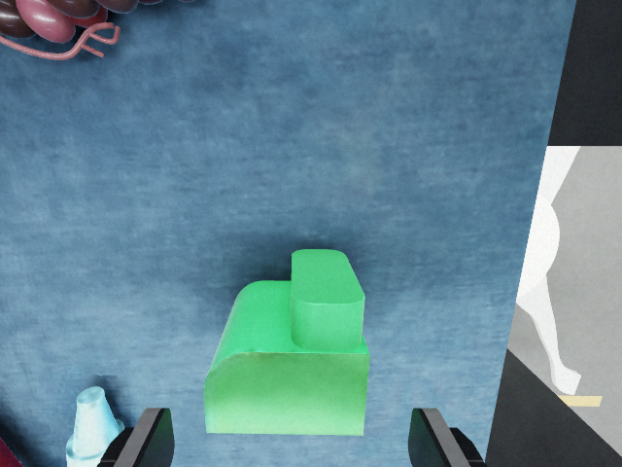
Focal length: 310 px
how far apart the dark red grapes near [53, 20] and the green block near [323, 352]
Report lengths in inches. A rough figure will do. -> I'd say 6 inches.
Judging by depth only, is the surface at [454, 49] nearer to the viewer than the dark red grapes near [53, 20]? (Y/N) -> N.
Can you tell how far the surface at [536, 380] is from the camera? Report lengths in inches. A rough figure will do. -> Estimated at 20 inches.
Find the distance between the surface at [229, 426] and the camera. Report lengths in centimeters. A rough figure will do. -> The depth is 12 centimeters.
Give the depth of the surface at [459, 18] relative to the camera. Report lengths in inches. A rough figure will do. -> Approximately 6 inches.
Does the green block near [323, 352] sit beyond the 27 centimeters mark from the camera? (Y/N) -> N.
